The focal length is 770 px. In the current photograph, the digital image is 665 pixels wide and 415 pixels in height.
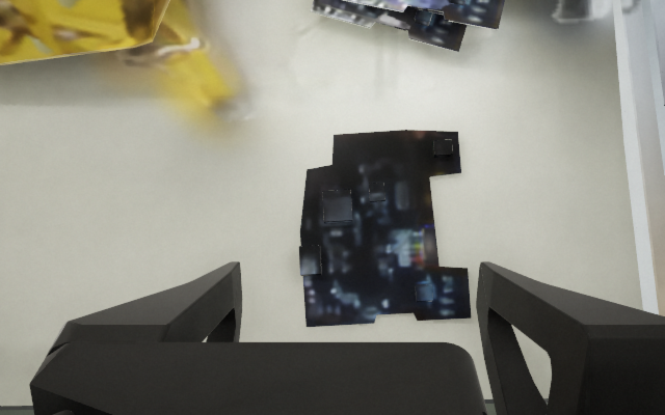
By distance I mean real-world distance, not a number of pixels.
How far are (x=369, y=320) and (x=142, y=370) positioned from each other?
0.386 feet

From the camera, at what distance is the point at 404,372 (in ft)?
0.391

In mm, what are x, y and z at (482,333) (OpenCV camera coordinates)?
(39, 33, 200)

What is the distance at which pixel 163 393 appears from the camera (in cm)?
11.9

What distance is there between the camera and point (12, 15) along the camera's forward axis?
8.85 inches

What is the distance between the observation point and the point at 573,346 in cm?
13.5

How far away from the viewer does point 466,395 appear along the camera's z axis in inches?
4.48

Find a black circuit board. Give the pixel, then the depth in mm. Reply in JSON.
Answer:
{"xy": [390, 210], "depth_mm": 239}

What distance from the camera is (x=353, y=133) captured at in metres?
0.245

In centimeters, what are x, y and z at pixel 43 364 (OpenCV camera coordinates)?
(-4.7, 2.5, 12.3)

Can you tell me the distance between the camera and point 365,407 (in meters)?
0.113

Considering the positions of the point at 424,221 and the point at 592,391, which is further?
the point at 424,221

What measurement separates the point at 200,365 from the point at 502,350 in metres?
0.092

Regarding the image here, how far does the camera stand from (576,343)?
0.133m

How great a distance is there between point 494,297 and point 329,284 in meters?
0.063

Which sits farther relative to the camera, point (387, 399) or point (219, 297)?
point (219, 297)

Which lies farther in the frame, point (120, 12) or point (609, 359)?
point (120, 12)
